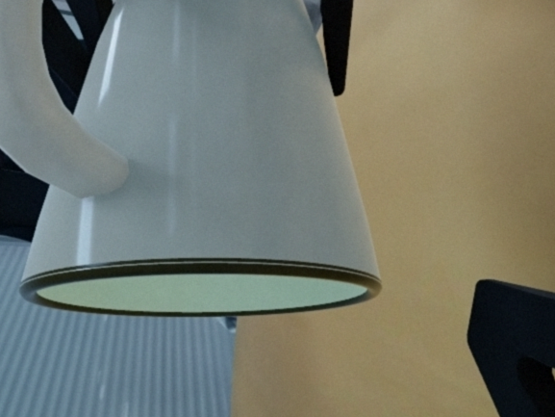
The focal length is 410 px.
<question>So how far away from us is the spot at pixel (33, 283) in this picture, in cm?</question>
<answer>6.8</answer>
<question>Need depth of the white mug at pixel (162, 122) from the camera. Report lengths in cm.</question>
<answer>7.0</answer>
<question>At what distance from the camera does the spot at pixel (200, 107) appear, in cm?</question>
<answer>7.1</answer>
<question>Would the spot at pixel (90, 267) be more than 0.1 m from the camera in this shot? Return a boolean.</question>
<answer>False</answer>
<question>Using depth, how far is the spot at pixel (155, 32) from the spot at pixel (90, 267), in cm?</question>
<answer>4.9</answer>
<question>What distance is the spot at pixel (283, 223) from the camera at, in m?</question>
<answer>0.066</answer>
